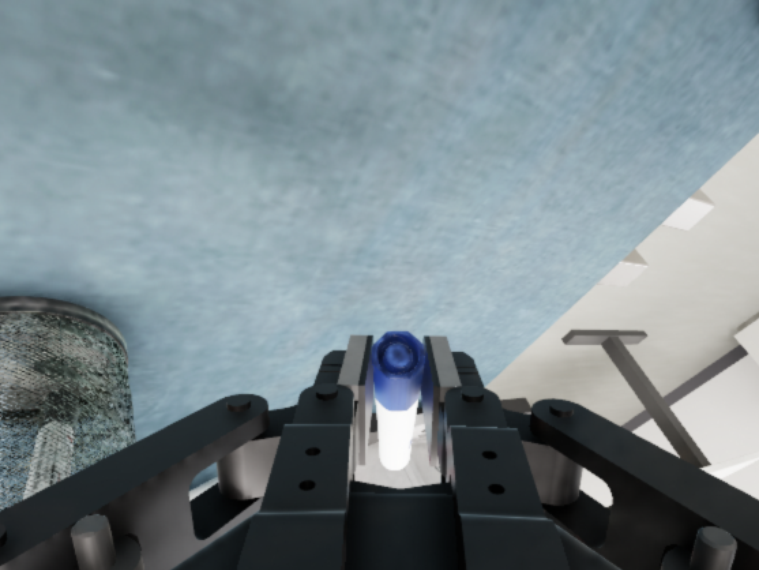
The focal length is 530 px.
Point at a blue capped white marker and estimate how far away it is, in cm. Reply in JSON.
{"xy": [401, 445], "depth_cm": 21.9}
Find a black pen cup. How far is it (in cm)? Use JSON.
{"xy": [48, 368], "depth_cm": 19.8}
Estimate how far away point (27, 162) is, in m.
0.171
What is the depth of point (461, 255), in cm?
29.7
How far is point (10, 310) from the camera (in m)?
0.204
